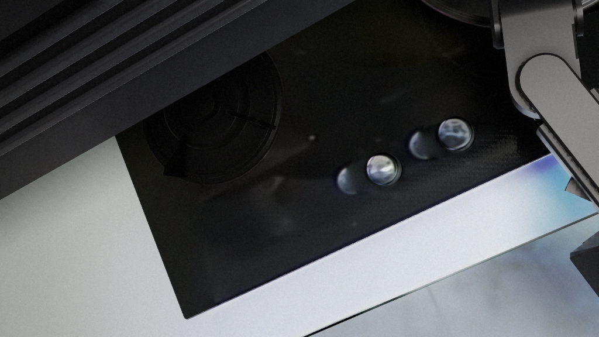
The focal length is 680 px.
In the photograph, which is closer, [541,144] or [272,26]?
[272,26]

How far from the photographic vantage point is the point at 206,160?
0.964m

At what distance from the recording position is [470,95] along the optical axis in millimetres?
857

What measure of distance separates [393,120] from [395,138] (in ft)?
0.079

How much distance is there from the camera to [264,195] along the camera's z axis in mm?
936

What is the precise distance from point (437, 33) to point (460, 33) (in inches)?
1.17

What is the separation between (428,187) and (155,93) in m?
0.444

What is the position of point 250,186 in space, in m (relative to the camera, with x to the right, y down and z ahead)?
(-0.068, 0.026, 0.943)

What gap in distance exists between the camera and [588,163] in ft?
1.790

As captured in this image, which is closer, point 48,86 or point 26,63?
point 26,63

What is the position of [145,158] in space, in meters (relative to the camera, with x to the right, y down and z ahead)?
(-0.228, -0.015, 0.999)

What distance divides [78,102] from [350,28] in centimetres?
51.2

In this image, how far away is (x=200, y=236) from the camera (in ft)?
3.154

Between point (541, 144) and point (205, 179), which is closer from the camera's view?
point (541, 144)

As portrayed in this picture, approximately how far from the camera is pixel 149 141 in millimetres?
983

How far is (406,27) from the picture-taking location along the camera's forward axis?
0.889 metres

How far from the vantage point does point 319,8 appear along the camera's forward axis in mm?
506
